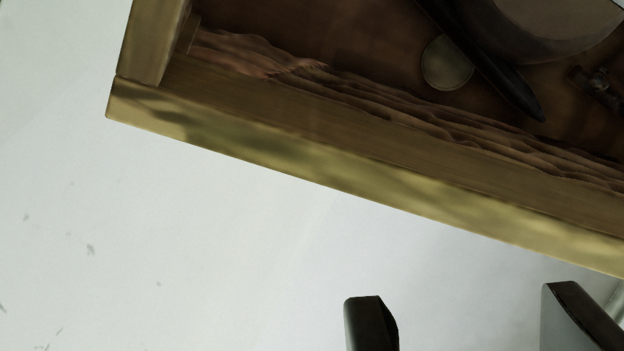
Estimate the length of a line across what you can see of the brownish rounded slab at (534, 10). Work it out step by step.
Real size ≈ 5.4 cm
Opposite edges: (456, 10), (623, 10)
Apparent size = 623 − 456 = 167 px
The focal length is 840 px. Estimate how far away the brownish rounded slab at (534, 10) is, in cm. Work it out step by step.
Depth = focal length × real size ÷ apparent size = 840 × 5.4 ÷ 167 = 27.2 cm
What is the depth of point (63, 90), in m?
0.511
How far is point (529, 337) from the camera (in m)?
0.598
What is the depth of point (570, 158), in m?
0.297
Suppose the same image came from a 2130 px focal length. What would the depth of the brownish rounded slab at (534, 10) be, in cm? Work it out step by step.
Depth = focal length × real size ÷ apparent size = 2130 × 5.4 ÷ 167 = 68.9 cm
